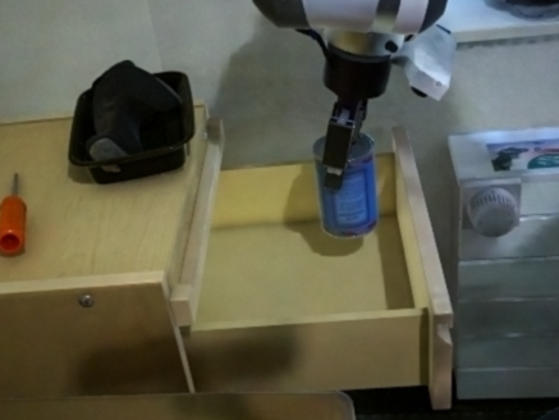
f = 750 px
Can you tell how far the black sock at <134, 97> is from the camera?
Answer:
36.1 inches
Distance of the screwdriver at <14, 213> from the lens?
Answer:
31.2 inches
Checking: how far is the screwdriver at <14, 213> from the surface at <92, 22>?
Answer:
15.6 inches
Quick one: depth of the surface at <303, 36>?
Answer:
42.1 inches
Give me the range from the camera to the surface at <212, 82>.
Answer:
44.0 inches
